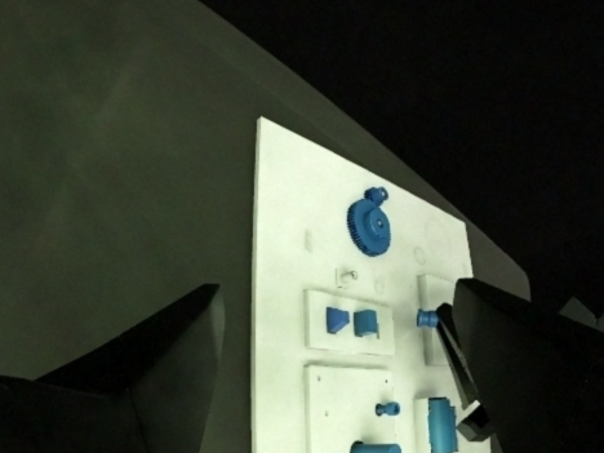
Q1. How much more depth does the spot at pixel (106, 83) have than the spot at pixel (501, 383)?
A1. Roughly 24.8 centimetres

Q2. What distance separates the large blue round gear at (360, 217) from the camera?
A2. Roughly 47.3 centimetres

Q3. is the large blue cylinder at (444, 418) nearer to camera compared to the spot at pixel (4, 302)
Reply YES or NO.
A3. NO

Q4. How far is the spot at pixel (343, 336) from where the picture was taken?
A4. Roughly 40.4 centimetres

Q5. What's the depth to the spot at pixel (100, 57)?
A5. Roughly 33.2 centimetres

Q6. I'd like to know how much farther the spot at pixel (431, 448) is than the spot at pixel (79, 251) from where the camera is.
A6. Roughly 14.1 centimetres

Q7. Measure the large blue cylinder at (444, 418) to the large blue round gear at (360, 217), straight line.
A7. Roughly 22.7 centimetres

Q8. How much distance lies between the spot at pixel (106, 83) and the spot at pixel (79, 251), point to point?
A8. Roughly 13.8 centimetres

